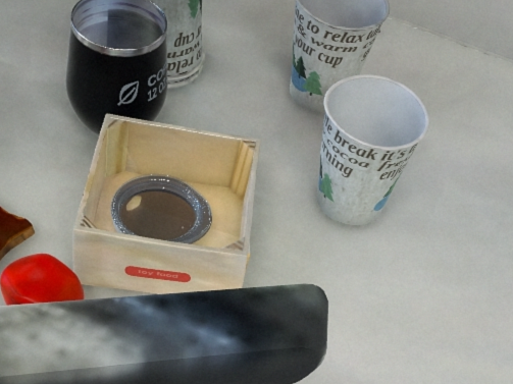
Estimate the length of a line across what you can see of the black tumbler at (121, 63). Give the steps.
Real span ≈ 8.4 cm
Edges: (67, 63), (167, 63)
Span in the image = 167 - 67 = 100 px
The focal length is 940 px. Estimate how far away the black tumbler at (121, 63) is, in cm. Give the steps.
Distance from the camera = focal length × real span / span in the image = 940 × 8.4 / 100 = 79.0 cm
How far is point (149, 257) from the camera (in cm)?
72.1
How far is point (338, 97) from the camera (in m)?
0.795
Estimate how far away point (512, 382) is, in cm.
76.6
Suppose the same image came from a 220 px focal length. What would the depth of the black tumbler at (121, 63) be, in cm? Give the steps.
Distance from the camera = focal length × real span / span in the image = 220 × 8.4 / 100 = 18.5 cm
